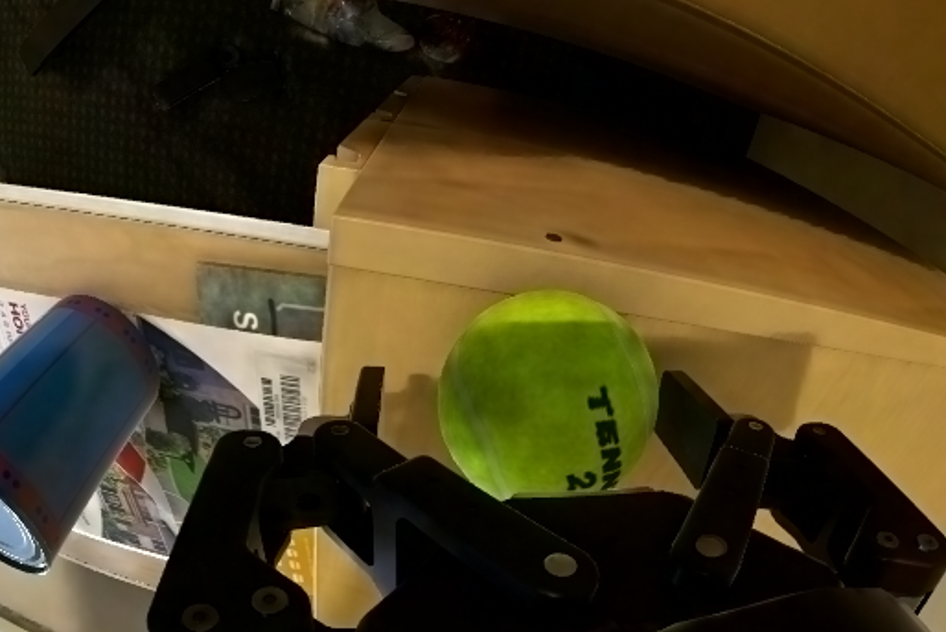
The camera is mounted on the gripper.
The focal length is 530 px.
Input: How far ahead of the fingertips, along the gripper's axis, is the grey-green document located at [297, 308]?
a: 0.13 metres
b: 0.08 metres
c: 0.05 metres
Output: c
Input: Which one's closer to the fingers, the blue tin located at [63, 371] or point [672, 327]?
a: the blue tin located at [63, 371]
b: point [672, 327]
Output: b
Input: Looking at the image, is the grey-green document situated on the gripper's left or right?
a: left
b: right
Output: a
